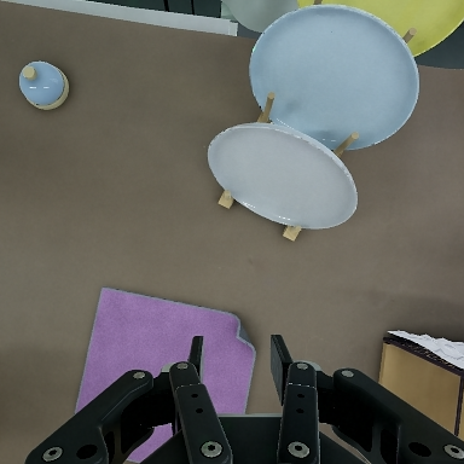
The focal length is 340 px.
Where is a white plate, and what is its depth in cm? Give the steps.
Pixel: (261, 156)
Endpoints: (212, 139), (355, 211)
Size in the image = √((355 - 212)² + (211 - 139)²) = 160 px
Actual size ≈ 18.3 cm
Depth = focal length · actual size / size in the image = 340 · 18.3 / 160 = 38.9 cm
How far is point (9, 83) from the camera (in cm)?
52.4
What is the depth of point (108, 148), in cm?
51.5
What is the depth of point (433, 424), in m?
0.114
